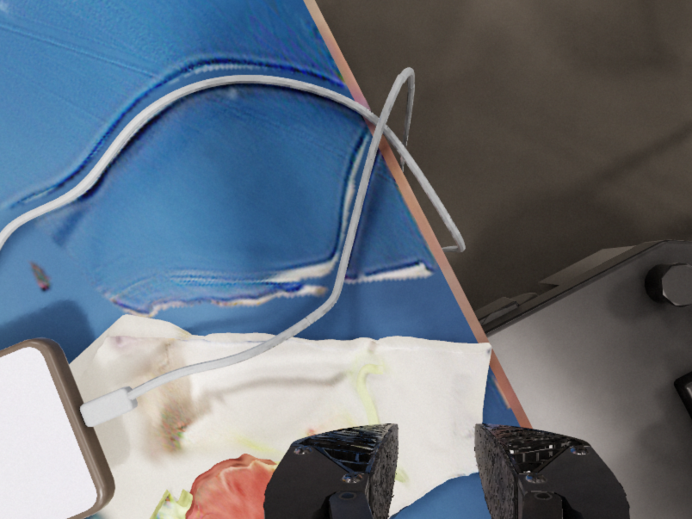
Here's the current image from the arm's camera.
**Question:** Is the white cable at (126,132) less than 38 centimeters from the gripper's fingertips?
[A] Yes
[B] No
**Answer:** A

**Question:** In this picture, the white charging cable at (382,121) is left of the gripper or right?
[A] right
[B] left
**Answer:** B

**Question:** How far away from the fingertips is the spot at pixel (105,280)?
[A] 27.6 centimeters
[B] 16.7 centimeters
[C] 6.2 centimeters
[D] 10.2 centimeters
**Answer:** B

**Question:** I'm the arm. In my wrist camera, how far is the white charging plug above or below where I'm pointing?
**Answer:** 0.7 centimeters up

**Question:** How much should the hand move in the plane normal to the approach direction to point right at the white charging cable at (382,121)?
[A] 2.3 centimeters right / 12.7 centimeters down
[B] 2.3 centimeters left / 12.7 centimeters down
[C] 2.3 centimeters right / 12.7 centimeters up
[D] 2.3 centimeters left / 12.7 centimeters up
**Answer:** D

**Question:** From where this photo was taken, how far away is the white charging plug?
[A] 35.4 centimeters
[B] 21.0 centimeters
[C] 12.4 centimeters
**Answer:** B

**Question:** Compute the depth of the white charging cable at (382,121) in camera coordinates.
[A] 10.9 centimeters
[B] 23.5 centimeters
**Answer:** B

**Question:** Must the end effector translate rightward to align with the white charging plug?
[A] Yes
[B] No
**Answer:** B

